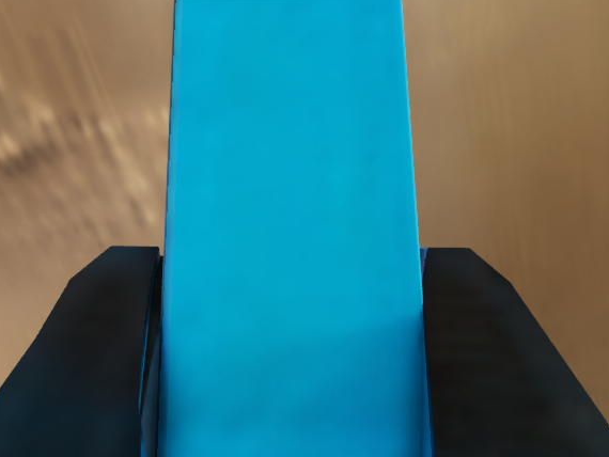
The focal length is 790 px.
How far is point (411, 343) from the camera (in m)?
0.088
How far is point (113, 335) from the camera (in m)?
0.086
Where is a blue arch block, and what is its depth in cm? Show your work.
Location: (291, 245)
Edge pixels: (164, 220), (417, 225)
Span in pixels = sqrt((417 - 164)^2 + (225 - 220)^2) = 253 px
True span: about 3.0 cm
Depth = focal length * true span / span in pixels = 790 * 3.0 / 253 = 9.4 cm
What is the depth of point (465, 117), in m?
0.181
